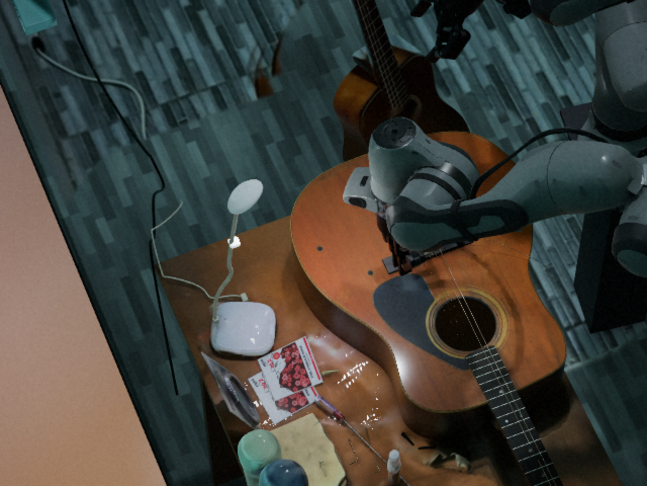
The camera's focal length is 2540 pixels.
The real-world distance between the string package @ 282,381 and the small slim bottle @ 395,458 is approximately 0.28 meters.
The z-distance from the camera to the string package @ 282,381 is 4.30 meters.
Seen from the camera, the surface at 352,325 lies at a depth of 4.26 meters.
Relative to the camera, the small slim bottle @ 395,458 sits at a depth of 4.12 meters.
The surface at 341,299 appears at a camera distance of 4.25 meters.
The z-distance from the camera to the screwdriver @ 324,403 is 4.27 meters.
Seen from the camera, the surface at 543,394 lies at a depth of 4.25 meters.
